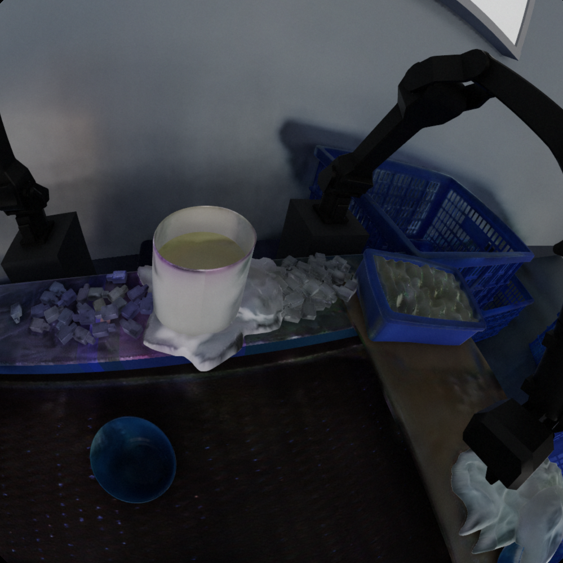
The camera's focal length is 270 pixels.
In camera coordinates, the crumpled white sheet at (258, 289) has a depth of 36.1 cm.
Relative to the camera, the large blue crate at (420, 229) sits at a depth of 137.7 cm.
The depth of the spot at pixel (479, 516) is 17.2 cm.
